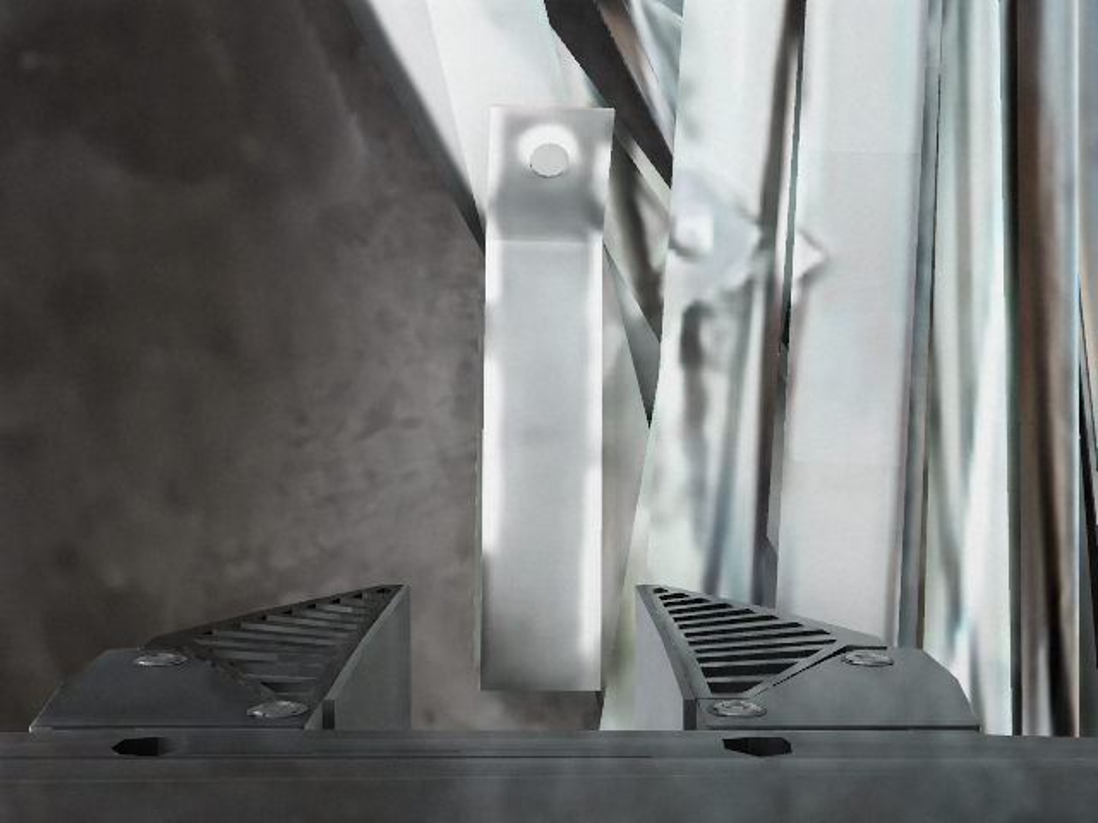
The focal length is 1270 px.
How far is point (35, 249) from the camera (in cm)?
21.7
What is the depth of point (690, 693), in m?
0.123
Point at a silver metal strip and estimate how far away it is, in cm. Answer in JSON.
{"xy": [917, 383], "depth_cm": 19.6}
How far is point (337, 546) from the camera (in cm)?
24.1
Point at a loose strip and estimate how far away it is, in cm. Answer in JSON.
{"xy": [728, 438], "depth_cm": 20.1}
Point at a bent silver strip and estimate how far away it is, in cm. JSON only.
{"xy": [560, 561], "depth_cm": 19.6}
